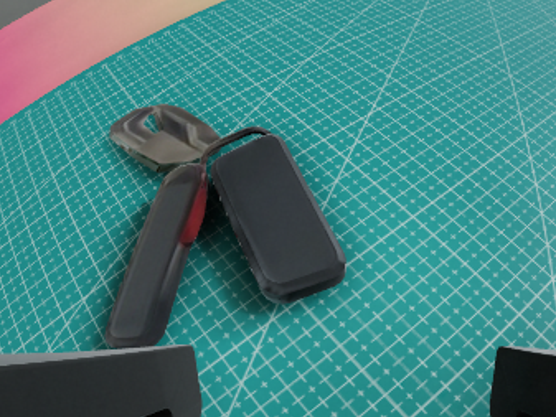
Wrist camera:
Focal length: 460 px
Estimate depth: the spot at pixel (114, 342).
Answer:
13.7 cm
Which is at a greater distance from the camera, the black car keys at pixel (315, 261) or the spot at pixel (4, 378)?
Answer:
the black car keys at pixel (315, 261)
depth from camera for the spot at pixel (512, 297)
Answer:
13.2 cm
